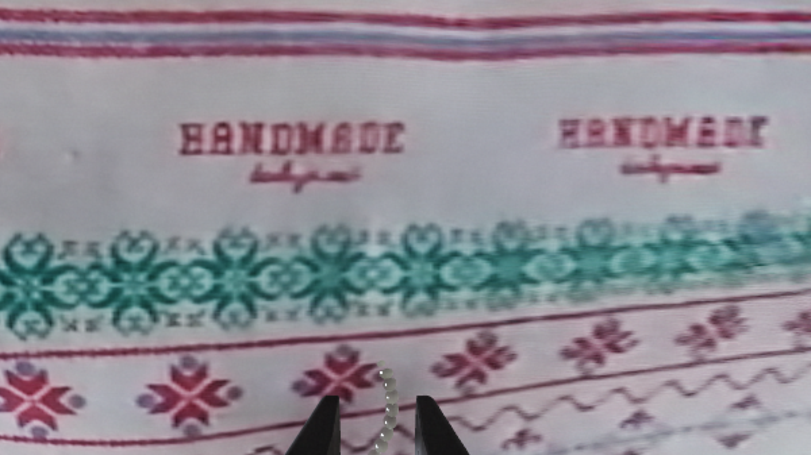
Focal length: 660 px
> Fingertips to point <389, 369>, what's the distance? Give it in centimetres. Roughly is fine. Use a full sentence.
The gap from the gripper tips to point <389, 369> is around 1 cm.
> point <389, 411> less than 2 cm from the end effector fingertips
(Y/N)
Y
